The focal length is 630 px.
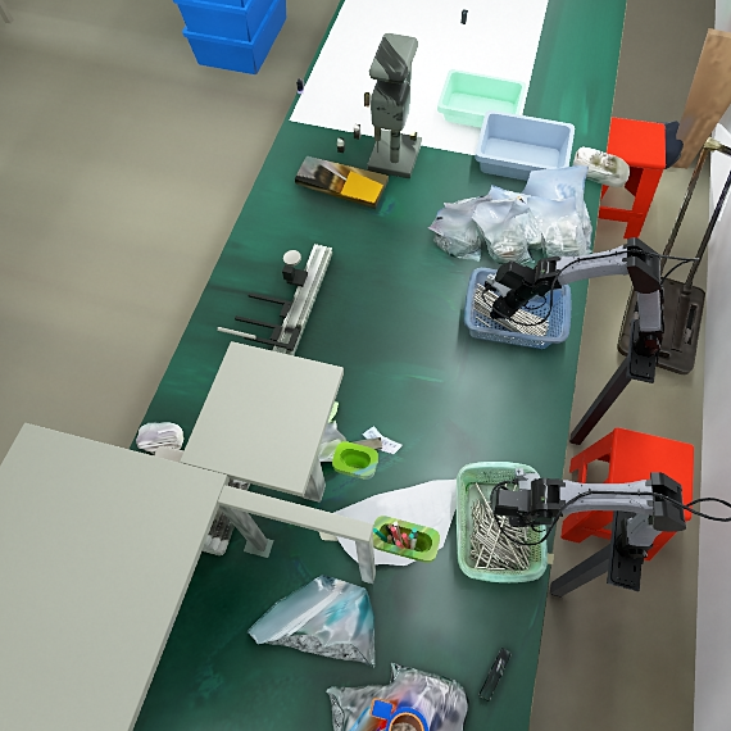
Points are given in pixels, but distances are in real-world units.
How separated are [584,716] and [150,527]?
5.652ft

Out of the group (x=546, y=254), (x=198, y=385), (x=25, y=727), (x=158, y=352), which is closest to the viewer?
(x=25, y=727)

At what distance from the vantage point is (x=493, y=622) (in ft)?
5.08

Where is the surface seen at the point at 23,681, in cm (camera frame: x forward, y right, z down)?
(103.9, -56.4, 52.2)

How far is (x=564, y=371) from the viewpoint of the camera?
1.88 m

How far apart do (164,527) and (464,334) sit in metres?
1.12

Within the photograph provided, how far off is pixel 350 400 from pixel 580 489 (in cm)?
75.7

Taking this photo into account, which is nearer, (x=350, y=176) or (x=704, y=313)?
(x=350, y=176)

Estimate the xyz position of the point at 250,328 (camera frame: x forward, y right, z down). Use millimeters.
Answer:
(1973, -358, -114)

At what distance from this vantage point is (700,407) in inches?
103.20

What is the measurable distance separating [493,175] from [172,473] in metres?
1.61

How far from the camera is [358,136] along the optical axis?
2.34 metres

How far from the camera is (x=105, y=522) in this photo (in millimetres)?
1162

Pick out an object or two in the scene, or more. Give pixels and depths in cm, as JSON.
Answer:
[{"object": "plastic bag", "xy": [314, 626], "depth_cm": 152.8}, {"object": "green plastic basket", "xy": [467, 498], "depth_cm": 169.7}, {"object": "blue plastic basket", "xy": [468, 318], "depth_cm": 185.6}, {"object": "folding hand trolley", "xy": [684, 319], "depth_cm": 271.3}, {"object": "green bin", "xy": [455, 100], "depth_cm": 244.3}, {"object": "blue bin", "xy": [531, 151], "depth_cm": 230.3}]

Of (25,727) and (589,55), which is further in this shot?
(589,55)

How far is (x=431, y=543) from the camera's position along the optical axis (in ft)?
4.36

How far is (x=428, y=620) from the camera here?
1.56 m

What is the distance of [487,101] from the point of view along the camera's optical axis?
7.995 ft
